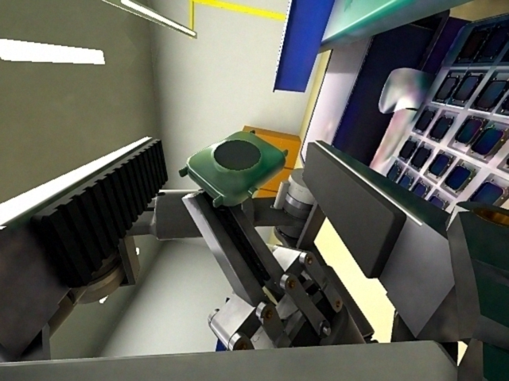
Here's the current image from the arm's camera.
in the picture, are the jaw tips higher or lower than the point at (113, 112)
lower
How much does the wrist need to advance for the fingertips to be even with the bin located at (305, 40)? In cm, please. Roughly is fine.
36 cm
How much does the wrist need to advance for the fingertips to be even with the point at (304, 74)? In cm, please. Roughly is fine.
38 cm
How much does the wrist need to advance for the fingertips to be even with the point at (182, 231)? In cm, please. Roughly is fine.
14 cm
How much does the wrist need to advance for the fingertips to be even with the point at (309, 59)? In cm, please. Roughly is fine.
37 cm
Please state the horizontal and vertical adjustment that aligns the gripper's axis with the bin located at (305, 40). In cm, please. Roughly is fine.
right by 13 cm, then up by 11 cm
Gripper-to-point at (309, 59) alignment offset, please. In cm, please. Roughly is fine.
right by 14 cm, then up by 8 cm
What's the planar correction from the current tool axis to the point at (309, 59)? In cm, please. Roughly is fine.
right by 14 cm, then up by 8 cm
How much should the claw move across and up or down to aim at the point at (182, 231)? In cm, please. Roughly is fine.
left by 9 cm, then down by 16 cm
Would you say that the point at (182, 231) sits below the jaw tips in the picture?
yes
